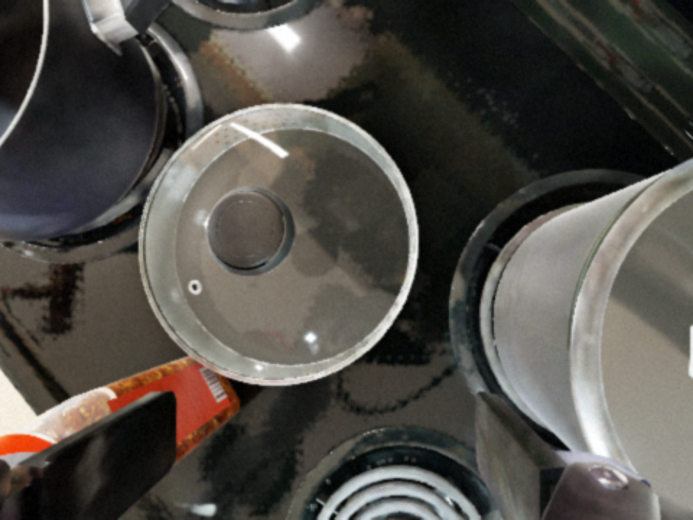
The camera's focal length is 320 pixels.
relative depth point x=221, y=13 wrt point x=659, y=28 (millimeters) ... 72
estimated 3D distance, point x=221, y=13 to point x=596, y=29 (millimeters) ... 312
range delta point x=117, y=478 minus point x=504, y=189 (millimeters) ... -171
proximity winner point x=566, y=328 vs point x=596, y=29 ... point x=566, y=328
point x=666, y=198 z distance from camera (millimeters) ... 113
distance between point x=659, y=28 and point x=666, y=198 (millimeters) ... 214
